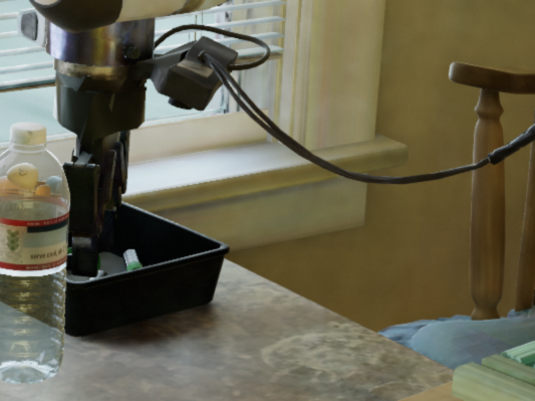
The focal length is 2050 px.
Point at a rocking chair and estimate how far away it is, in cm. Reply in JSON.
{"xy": [484, 295], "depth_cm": 202.1}
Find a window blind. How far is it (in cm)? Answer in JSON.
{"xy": [25, 83], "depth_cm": 208.0}
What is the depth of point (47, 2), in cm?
148.5
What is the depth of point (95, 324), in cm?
163.9
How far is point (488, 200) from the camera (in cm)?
200.4
